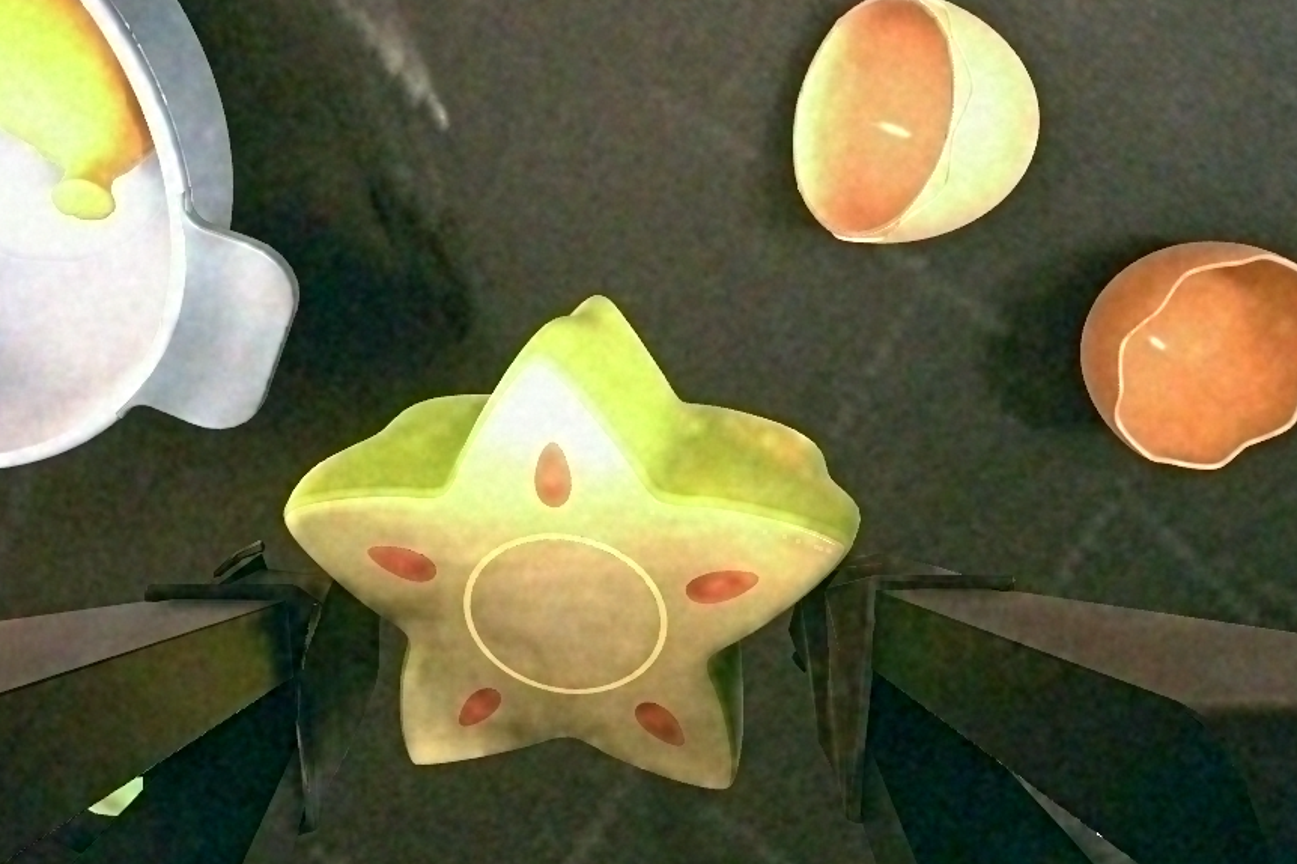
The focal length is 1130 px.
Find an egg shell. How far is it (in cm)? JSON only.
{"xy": [936, 89], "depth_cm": 21.5}
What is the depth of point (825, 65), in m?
0.210
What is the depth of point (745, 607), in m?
0.099
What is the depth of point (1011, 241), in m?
0.231
